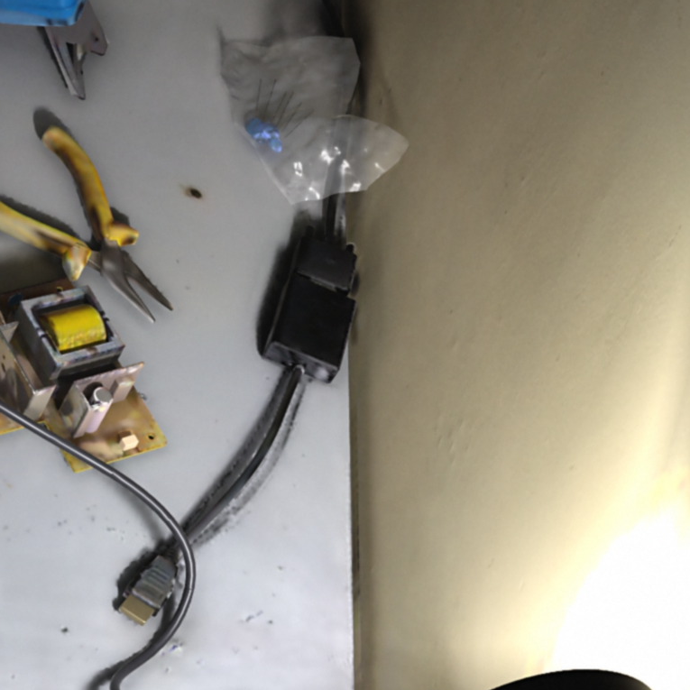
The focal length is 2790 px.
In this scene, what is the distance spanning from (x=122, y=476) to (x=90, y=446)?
6.3cm

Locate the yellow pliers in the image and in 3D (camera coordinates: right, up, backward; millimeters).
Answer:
(118, 263), at (-118, 42, -1455)

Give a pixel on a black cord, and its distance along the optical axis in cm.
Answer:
(136, 491), 133.1 cm

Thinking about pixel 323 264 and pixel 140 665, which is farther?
pixel 323 264

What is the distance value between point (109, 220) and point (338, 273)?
128 mm

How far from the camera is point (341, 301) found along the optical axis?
1.491 meters

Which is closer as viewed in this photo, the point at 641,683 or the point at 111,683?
the point at 641,683

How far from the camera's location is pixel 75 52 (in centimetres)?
153.0

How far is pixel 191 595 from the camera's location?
1.340 metres

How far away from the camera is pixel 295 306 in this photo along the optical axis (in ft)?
4.846

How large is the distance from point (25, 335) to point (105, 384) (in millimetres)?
47

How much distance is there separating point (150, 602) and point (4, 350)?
145 mm

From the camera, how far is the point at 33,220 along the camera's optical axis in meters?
1.449

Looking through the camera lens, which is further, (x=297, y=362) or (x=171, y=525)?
(x=297, y=362)

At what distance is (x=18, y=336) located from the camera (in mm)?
1406

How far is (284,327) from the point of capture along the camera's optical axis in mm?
1465

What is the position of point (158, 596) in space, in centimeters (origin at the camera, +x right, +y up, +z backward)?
(-9.0, -12.1, -134.2)

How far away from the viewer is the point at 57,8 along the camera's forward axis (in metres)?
1.471

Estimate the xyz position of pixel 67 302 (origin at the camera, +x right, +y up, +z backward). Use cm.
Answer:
(-14.0, 2.1, -140.9)

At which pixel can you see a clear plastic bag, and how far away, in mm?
(294,150), 1524 mm

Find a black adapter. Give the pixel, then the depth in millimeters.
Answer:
(313, 317), 1477 millimeters
